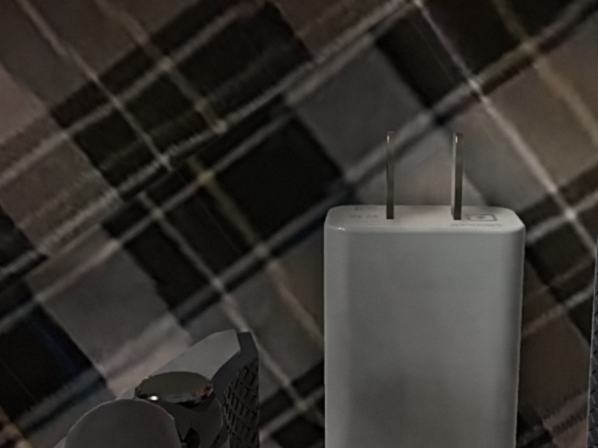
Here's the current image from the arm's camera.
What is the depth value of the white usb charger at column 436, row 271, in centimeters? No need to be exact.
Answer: 14 cm
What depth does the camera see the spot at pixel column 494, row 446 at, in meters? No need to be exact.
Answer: 0.15 m
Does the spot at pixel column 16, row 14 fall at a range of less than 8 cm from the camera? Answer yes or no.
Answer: no
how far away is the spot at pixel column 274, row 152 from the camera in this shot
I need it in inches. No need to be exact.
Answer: 6 in
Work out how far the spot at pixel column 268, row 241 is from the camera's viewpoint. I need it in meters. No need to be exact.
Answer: 0.17 m
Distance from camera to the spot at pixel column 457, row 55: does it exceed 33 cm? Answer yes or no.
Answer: no
